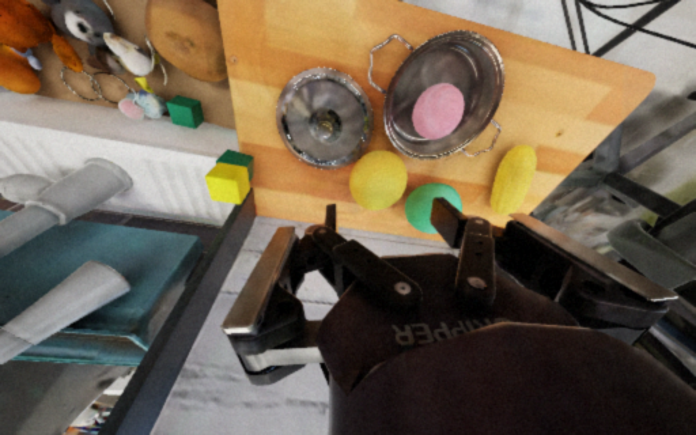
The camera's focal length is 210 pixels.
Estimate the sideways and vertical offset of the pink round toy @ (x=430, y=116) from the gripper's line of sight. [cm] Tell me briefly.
Move the gripper 4.0 cm right and 6.3 cm up.
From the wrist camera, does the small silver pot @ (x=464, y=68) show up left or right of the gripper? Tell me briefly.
Hmm, right.
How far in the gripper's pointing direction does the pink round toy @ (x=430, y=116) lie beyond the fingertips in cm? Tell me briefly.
3.4 cm ahead.
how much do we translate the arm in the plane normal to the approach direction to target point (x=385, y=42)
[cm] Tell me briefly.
Jog 0.2 cm right and 11.3 cm up.
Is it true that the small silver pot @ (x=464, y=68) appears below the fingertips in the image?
No.
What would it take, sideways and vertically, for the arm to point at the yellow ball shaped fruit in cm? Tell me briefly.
It needs 1.2 cm right and 0.6 cm up.
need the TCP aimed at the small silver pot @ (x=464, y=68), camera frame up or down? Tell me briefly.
Should be up.
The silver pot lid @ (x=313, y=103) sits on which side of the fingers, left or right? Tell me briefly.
My answer: left.
